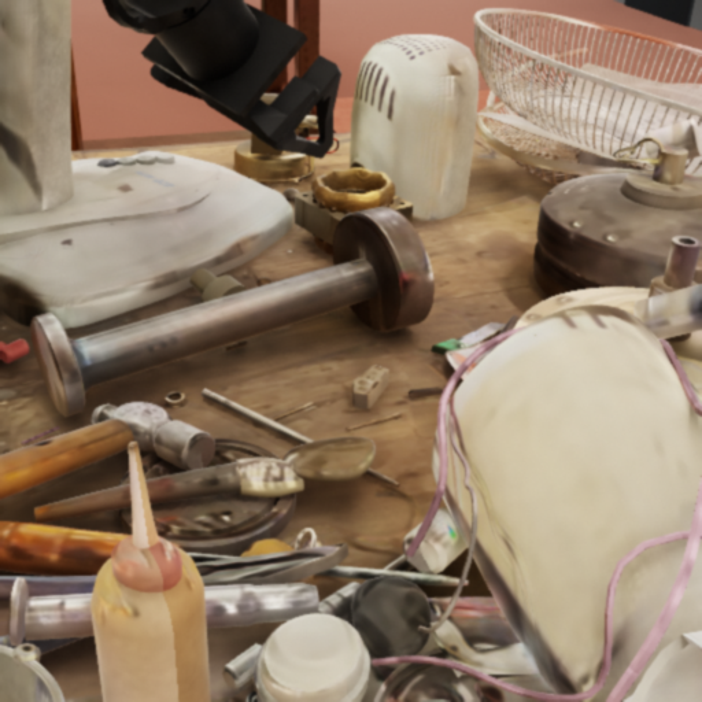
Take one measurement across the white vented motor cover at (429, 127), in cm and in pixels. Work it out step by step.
True size ≈ 10.7 cm
Edge pixels: (351, 119), (474, 133)
Size in the image = √((474 - 351)² + (133 - 119)²) = 124 px
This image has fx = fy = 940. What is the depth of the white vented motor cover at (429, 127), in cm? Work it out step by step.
Depth = focal length · true size / size in the image = 940 · 10.7 / 124 = 81.1 cm
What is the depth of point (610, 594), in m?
0.32
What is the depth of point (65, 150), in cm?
69.2
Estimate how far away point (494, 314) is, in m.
0.68
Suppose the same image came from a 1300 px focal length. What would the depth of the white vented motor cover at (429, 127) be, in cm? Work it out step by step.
Depth = focal length · true size / size in the image = 1300 · 10.7 / 124 = 112.2 cm
